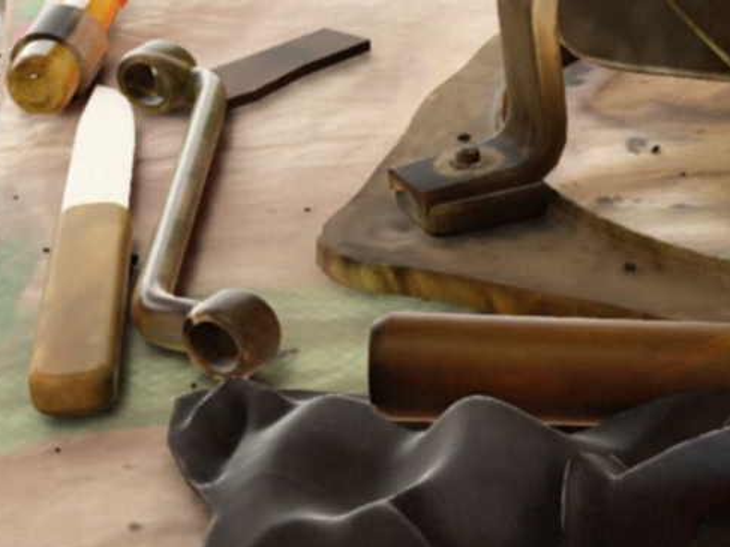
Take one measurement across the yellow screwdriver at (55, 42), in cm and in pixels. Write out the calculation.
Physical span ≈ 2.4 cm
Endpoints: (28, 25), (98, 70)
Apparent span = sqrt((98 - 28)^2 + (70 - 25)^2) = 83 px
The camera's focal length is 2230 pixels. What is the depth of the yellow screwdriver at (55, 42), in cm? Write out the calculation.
Distance from the camera = focal length * physical span / apparent span = 2230 * 2.4 / 83 = 64.5 cm
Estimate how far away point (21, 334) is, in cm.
52.8
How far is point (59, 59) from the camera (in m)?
0.649
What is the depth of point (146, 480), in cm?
46.4
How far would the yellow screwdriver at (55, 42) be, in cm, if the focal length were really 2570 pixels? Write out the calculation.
Distance from the camera = focal length * physical span / apparent span = 2570 * 2.4 / 83 = 74.3 cm
